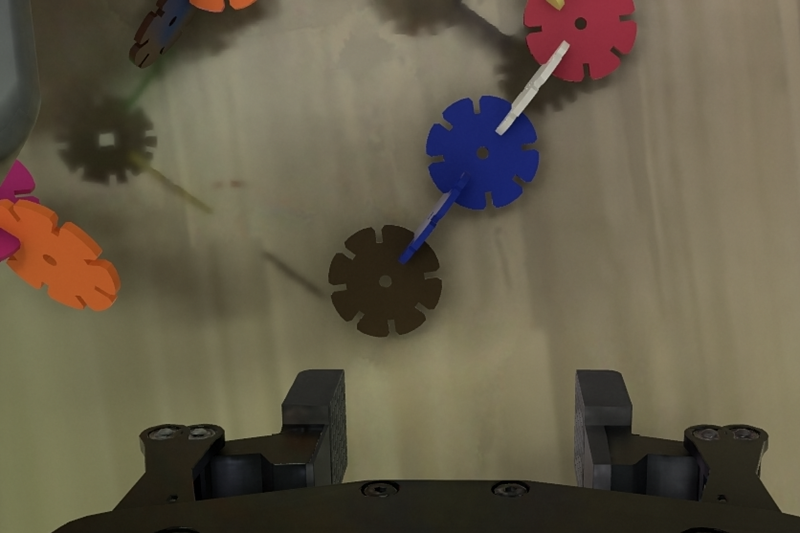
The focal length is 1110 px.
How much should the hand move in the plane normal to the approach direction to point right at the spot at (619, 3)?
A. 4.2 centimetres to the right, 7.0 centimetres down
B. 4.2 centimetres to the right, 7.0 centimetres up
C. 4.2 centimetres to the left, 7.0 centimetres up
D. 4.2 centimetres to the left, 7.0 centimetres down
B
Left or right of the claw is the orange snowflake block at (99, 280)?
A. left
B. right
A
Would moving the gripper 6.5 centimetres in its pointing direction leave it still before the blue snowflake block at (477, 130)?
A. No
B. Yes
B
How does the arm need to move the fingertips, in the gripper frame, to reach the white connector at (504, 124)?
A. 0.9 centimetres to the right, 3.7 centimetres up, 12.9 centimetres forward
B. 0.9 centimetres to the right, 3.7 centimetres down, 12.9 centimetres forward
A
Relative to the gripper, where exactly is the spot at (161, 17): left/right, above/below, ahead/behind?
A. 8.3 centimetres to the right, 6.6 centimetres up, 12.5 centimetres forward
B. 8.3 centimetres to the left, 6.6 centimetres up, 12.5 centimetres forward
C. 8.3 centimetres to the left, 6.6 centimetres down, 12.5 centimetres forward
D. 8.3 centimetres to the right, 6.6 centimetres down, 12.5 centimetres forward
B
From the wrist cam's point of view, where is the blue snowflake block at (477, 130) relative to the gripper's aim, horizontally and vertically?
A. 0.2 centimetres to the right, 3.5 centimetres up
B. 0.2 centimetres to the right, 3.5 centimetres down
A
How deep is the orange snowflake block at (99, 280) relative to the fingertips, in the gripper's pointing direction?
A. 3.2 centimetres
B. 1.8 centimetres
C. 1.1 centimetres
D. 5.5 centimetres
D
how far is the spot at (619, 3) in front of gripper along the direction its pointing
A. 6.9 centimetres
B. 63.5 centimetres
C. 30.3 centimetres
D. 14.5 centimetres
D
